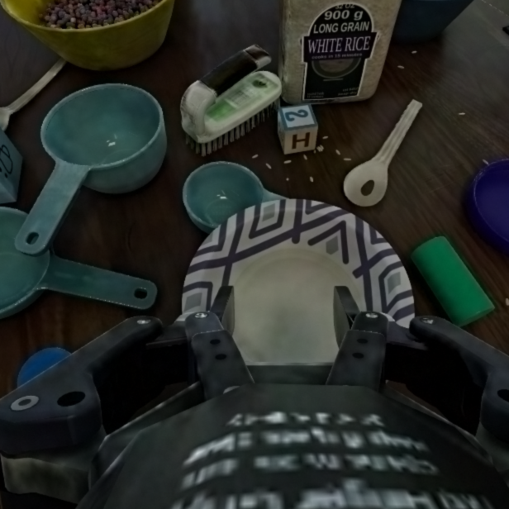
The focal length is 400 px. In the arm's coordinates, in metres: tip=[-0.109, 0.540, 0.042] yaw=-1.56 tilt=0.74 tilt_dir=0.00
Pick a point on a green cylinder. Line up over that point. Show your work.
Green cylinder: pixel (449, 289)
Spot straight below the gripper: (280, 354)
Gap right in the picture: about 0.116 m
Gap up in the picture: about 0.039 m
Picture right, in the arm's axes = (cos(yaw), sin(yaw)) = (cos(-1.56), sin(-1.56)) = (0.011, -1.000)
Picture up, in the arm's axes = (-sin(yaw), cos(yaw)) = (1.000, 0.011)
Move = gap right * picture right + gap up * picture up = 0.116 * (0.011, -1.000) + 0.039 * (1.000, 0.011) = (0.040, -0.116) m
Goal = tip + move = (-0.109, 0.540) + (0.040, -0.116) = (-0.069, 0.424) m
Length of the move = sqrt(0.040^2 + (-0.116)^2) = 0.123 m
Lined up before moving (within 0.02 m)? 0.123 >= 0.02, so no
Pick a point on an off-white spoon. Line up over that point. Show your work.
Off-white spoon: pixel (391, 144)
Spot straight below the gripper: (280, 354)
Gap right in the picture: about 0.106 m
Gap up in the picture: about 0.195 m
Picture right, in the arm's axes = (cos(yaw), sin(yaw)) = (cos(-1.56), sin(-1.56)) = (0.011, -1.000)
Picture up, in the arm's axes = (-sin(yaw), cos(yaw)) = (1.000, 0.011)
Move = gap right * picture right + gap up * picture up = 0.106 * (0.011, -1.000) + 0.195 * (1.000, 0.011) = (0.196, -0.104) m
Goal = tip + move = (-0.109, 0.540) + (0.196, -0.104) = (0.087, 0.436) m
Length of the move = sqrt(0.196^2 + (-0.104)^2) = 0.222 m
Lined up before moving (within 0.02 m)? 0.222 >= 0.02, so no
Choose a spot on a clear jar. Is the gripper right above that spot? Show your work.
Clear jar: pixel (333, 1)
Spot straight below the gripper: (280, 354)
Gap right in the picture: about 0.041 m
Gap up in the picture: about 0.245 m
Picture right, in the arm's axes = (cos(yaw), sin(yaw)) = (cos(-1.56), sin(-1.56)) = (0.011, -1.000)
Picture up, in the arm's axes = (-sin(yaw), cos(yaw)) = (1.000, 0.011)
Move = gap right * picture right + gap up * picture up = 0.041 * (0.011, -1.000) + 0.245 * (1.000, 0.011) = (0.245, -0.038) m
Goal = tip + move = (-0.109, 0.540) + (0.245, -0.038) = (0.136, 0.502) m
Length of the move = sqrt(0.245^2 + (-0.038)^2) = 0.248 m
Lined up (within 0.02 m)? 0.248 >= 0.02, so no
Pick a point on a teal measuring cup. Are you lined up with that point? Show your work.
Teal measuring cup: pixel (97, 129)
Spot straight below the gripper: (280, 354)
Gap right in the picture: about -0.162 m
Gap up in the picture: about 0.193 m
Picture right, in the arm's axes = (cos(yaw), sin(yaw)) = (cos(-1.56), sin(-1.56)) = (0.011, -1.000)
Picture up, in the arm's axes = (-sin(yaw), cos(yaw)) = (1.000, 0.011)
Move = gap right * picture right + gap up * picture up = -0.162 * (0.011, -1.000) + 0.193 * (1.000, 0.011) = (0.191, 0.164) m
Goal = tip + move = (-0.109, 0.540) + (0.191, 0.164) = (0.082, 0.704) m
Length of the move = sqrt(0.191^2 + 0.164^2) = 0.252 m
Lined up (within 0.02 m)? 0.252 >= 0.02, so no
